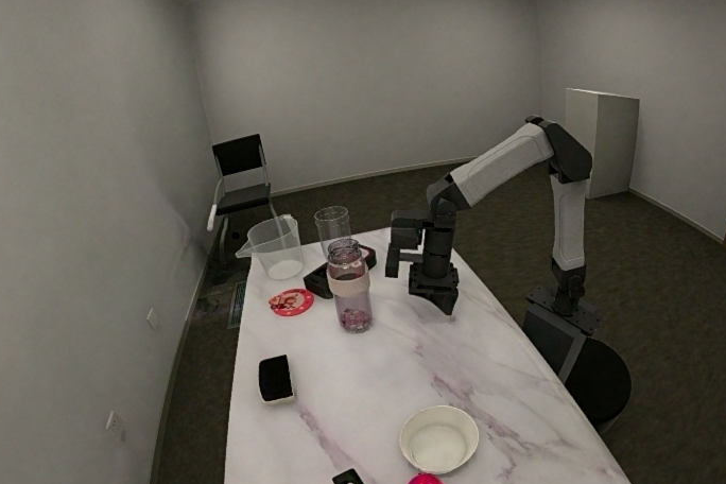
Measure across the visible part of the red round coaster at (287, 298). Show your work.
True span ≈ 11.5 cm
Opposite edges: (272, 310), (313, 294)
Span in pixels = √((313 − 272)² + (310 − 294)²) = 44 px
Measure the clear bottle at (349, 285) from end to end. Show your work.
True span ≈ 20.6 cm
Opposite edges: (342, 238), (357, 331)
Span in pixels = √((357 − 342)² + (331 − 238)²) = 94 px
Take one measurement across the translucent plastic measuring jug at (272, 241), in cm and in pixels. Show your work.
True span ≈ 18.5 cm
Opposite edges: (251, 228), (303, 260)
Span in pixels = √((303 − 251)² + (260 − 228)²) = 61 px
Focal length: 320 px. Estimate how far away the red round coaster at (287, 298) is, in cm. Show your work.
Depth = focal length × true span / span in pixels = 320 × 11.5 / 44 = 83.6 cm
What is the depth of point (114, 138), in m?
1.284
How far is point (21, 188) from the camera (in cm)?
63.7
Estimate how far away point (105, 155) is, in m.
1.201
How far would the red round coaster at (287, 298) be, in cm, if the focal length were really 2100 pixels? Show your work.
Depth = focal length × true span / span in pixels = 2100 × 11.5 / 44 = 548.9 cm
